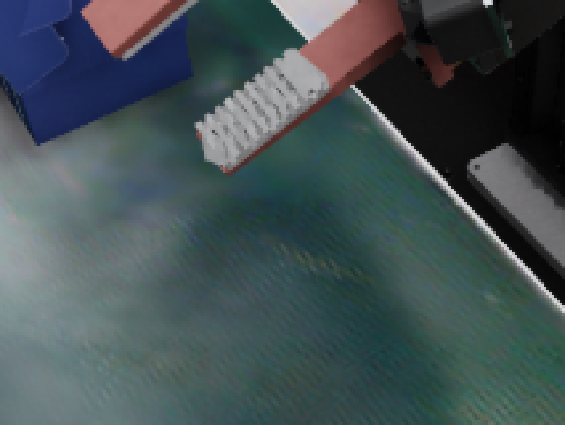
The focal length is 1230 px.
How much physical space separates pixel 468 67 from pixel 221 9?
612 mm

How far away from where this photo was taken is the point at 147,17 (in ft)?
1.056

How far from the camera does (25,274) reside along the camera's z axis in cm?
64.4

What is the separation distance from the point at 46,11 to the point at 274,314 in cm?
19.4

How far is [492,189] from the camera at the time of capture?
120.2 cm

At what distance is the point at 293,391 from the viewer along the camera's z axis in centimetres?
58.7

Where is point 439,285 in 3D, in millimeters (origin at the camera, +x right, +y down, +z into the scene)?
(77, 36, 622)

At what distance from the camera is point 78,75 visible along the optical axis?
0.685 meters

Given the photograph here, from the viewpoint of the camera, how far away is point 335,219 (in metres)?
0.654

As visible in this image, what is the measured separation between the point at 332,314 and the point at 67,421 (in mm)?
140

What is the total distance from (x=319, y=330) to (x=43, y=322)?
0.141 m

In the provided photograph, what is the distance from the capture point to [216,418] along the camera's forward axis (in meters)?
0.580

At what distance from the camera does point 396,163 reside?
2.218 ft

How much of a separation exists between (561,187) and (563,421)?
60.5 cm

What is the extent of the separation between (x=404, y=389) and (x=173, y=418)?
0.357ft

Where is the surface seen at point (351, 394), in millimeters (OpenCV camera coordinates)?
(32, 85, 584)

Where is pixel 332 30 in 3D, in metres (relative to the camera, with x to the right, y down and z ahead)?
(0.016, -0.058, 0.394)

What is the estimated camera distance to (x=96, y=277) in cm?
64.0
